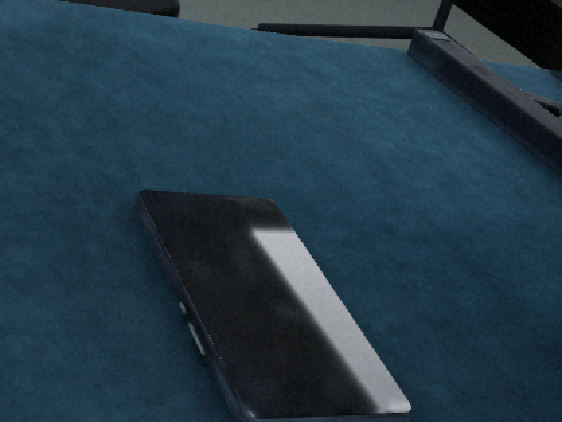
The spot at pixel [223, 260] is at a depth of 17 inches.
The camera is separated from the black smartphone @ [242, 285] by 17 inches.
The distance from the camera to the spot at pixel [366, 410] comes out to 15 inches.
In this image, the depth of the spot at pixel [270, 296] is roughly 17 inches.
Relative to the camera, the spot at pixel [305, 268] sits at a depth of 18 inches.
